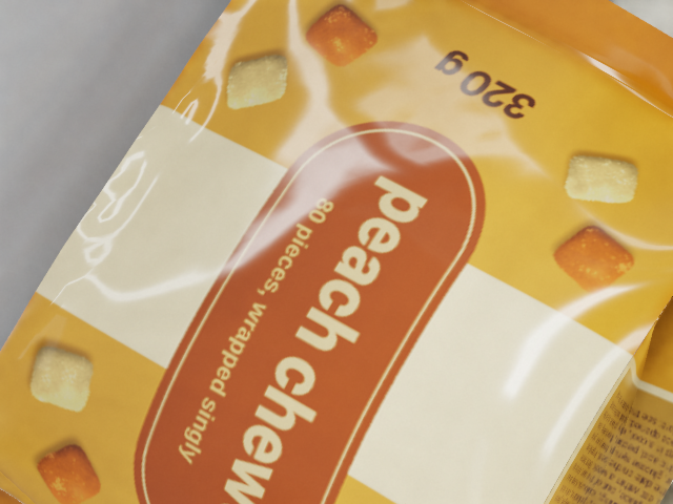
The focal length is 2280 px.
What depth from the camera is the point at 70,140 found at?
556 mm

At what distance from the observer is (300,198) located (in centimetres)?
50.6

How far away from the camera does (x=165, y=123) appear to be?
0.53m

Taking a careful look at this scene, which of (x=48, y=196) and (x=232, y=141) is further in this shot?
(x=48, y=196)

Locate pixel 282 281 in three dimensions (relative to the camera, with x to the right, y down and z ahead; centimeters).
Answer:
(-1.2, 0.7, 50.0)

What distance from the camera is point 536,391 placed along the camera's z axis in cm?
47.3

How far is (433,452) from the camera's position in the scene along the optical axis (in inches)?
18.81

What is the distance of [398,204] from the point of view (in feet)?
1.63

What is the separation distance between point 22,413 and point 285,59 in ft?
0.33

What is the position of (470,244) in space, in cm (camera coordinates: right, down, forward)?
(2.9, -0.2, 48.9)

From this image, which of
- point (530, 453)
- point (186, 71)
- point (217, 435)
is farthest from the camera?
point (186, 71)

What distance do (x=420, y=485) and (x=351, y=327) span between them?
1.50 inches

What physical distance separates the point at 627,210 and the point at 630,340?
31 millimetres

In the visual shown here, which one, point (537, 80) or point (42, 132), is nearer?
point (537, 80)

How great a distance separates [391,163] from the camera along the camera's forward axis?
50.3cm

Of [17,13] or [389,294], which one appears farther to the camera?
[17,13]

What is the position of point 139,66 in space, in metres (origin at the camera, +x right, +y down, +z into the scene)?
(-0.048, -0.046, 0.561)

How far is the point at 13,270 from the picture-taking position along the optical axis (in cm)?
56.2

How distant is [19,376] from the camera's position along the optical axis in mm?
521

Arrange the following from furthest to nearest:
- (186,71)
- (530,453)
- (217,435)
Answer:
(186,71), (217,435), (530,453)

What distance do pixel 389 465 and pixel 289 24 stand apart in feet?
0.36

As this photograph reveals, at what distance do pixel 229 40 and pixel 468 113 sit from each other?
6.3cm

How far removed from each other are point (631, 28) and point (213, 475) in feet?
0.45
